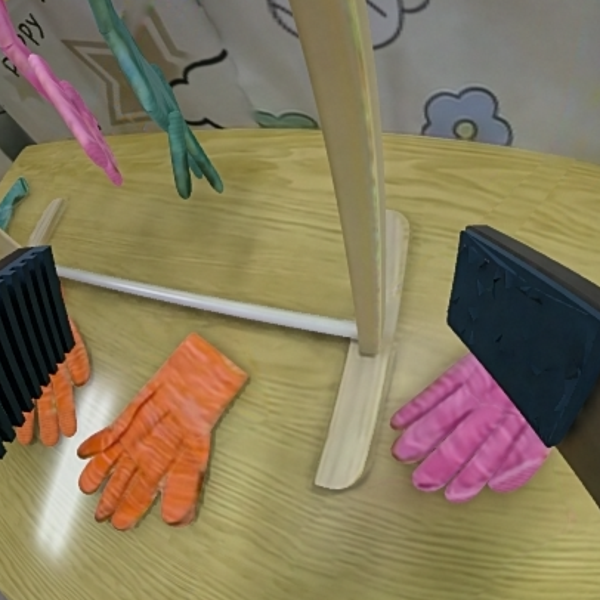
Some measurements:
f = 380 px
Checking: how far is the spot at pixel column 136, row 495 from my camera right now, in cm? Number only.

25

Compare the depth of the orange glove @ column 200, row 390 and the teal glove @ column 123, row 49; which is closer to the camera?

teal glove

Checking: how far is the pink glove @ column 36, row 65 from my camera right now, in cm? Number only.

14

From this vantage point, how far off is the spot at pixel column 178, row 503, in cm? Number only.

24

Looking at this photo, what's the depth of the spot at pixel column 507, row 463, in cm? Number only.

21

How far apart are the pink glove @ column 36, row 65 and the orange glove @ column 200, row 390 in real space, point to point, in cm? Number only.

24

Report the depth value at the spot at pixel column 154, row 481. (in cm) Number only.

25

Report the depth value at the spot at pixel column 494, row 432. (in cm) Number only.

22

